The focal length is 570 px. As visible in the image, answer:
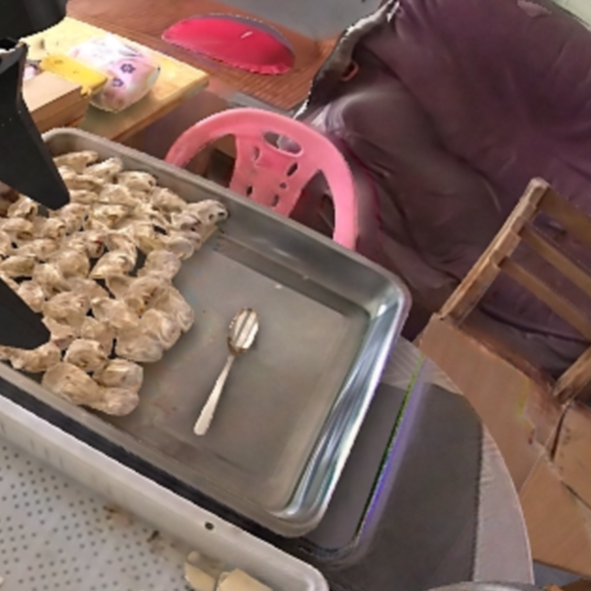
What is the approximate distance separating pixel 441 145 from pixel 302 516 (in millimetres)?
1305

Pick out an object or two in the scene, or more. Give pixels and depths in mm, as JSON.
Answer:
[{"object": "steel tray", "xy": [271, 424], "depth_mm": 546}, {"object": "red oval disc", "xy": [247, 55], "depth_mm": 1647}]

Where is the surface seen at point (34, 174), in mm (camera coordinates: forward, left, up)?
(240, 116, 59)

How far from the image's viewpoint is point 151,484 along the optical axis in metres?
0.421

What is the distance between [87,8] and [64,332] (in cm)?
144.9

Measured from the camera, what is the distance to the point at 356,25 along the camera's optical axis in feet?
4.614

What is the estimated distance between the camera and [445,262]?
131.8 cm

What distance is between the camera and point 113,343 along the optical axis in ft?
1.804

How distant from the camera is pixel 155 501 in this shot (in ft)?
1.370

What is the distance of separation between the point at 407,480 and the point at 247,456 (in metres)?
0.171

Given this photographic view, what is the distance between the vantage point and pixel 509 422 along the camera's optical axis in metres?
1.136

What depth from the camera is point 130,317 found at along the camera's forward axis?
1.748 ft

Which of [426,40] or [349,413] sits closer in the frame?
[349,413]

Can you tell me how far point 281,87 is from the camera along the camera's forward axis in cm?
161.6

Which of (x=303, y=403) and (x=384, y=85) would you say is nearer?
(x=303, y=403)

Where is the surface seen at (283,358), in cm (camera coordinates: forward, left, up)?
(60.0, 1.3, -6.6)

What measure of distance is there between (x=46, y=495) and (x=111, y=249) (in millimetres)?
289

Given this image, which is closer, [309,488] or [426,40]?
[309,488]
